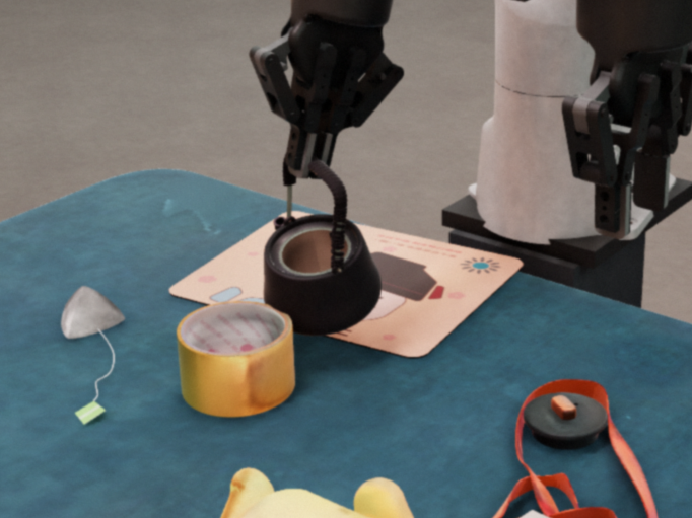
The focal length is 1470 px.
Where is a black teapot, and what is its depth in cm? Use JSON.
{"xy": [340, 299], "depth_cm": 114.7}
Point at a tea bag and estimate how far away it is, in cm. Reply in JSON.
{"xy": [75, 316], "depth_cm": 124.0}
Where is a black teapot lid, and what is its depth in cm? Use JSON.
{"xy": [582, 425], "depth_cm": 107.0}
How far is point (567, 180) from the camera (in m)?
1.358
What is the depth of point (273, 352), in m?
1.113
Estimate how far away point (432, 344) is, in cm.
121.6
